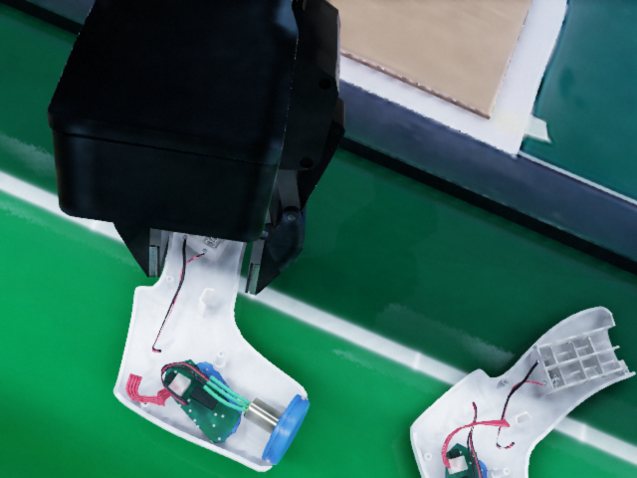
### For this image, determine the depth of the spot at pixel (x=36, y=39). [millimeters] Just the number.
424

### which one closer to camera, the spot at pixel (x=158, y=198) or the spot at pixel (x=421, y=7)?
spot at pixel (x=158, y=198)

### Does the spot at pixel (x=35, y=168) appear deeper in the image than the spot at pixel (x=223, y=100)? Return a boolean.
true

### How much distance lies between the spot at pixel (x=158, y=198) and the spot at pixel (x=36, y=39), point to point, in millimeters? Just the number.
329

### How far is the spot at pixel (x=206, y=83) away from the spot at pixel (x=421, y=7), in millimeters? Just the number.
345

